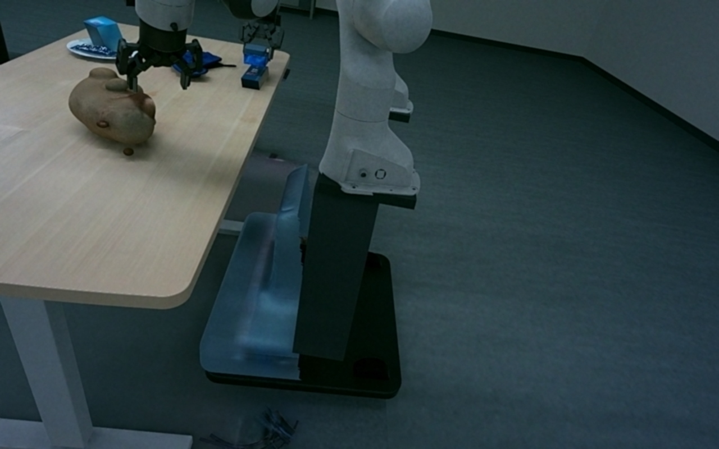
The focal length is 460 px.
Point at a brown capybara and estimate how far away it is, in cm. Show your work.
Position in the image: (103, 109)
Opposite edges: (75, 86), (153, 130)
Size in pixels = √((153 − 75)² + (130 − 86)²) = 90 px
True size ≈ 18.3 cm
Depth = focal length × true size ÷ size in pixels = 460 × 18.3 ÷ 90 = 93.5 cm
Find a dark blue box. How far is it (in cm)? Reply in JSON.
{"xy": [258, 77], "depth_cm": 139.4}
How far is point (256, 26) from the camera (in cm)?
140.2
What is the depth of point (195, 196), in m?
0.86
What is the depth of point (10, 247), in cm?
66.8
